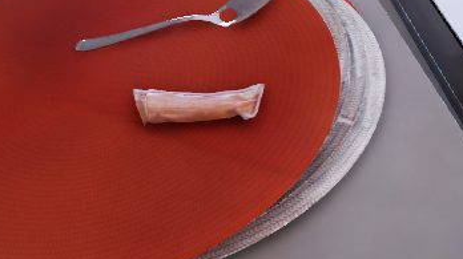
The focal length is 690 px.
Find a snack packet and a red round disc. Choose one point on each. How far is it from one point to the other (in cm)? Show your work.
Snack packet: pixel (200, 104), depth ≈ 45.7 cm
Red round disc: pixel (21, 122), depth ≈ 50.2 cm
Gap across the image ≈ 12.6 cm
Depth gap = 50.2 − 45.7 = 4.5 cm
Total distance = √(gap across the image² + depth gap²) = √(12.6² + 4.5²) = 13.4 cm
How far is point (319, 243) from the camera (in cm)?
38.5
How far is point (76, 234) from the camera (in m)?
0.407
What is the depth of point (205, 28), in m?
0.539
